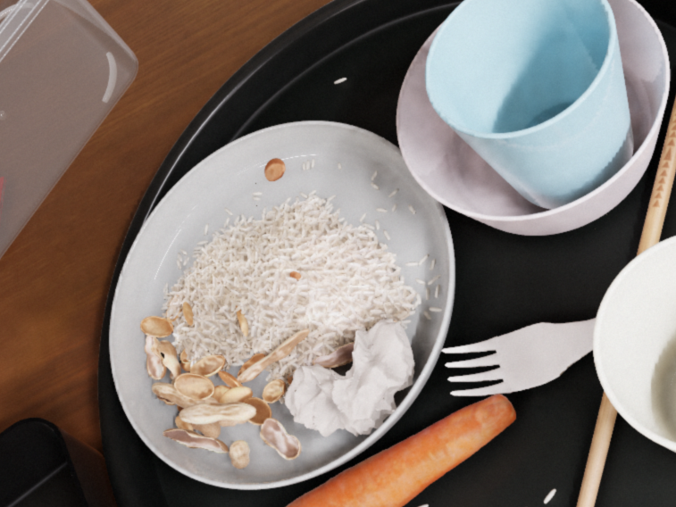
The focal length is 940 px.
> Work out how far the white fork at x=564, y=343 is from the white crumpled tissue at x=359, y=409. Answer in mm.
About 92 mm.
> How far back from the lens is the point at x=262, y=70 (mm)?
About 514 mm.
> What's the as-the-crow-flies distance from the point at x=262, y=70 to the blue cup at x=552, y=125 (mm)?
About 216 mm.
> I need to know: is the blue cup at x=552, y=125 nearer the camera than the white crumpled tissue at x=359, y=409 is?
Yes.
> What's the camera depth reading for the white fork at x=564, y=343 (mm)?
About 392 mm.
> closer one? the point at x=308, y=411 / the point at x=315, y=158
The point at x=308, y=411.
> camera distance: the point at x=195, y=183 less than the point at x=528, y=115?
No.
